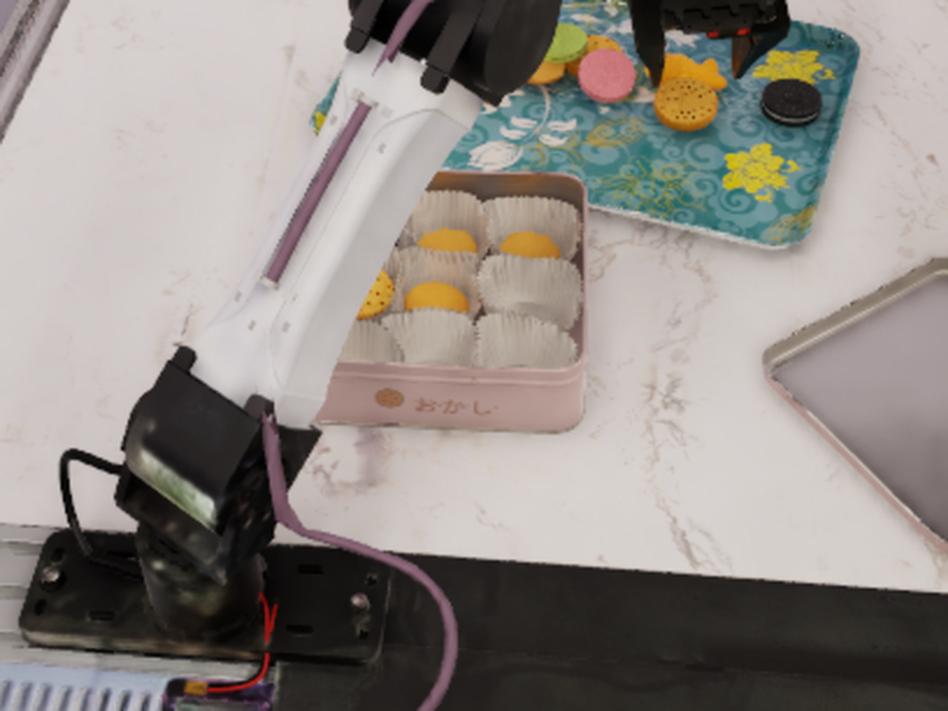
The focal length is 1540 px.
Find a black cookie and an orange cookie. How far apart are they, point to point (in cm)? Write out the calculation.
Black cookie: pixel (779, 101), depth ≈ 118.2 cm
Orange cookie: pixel (695, 96), depth ≈ 117.8 cm
Offset across the image ≈ 6.5 cm
Depth offset = 118.2 - 117.8 = 0.4 cm
Distance = √(offset across the image² + depth offset²) = √(6.5² + 0.4²) = 6.5 cm
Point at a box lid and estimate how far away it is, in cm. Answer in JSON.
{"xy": [907, 363], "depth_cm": 101.3}
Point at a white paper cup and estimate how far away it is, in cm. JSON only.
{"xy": [563, 286], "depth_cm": 103.2}
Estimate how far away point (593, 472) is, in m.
0.95
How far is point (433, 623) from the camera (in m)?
0.87
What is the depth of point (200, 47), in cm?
124.8
